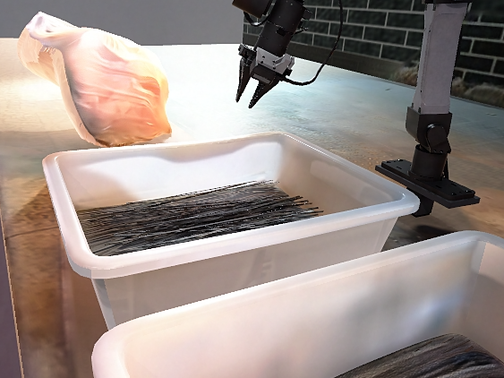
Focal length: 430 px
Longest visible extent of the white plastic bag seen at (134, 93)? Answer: approx. 377 mm
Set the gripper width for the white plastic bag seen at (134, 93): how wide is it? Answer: approx. 250 mm
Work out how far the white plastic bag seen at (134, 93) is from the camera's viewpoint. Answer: approx. 1045 mm
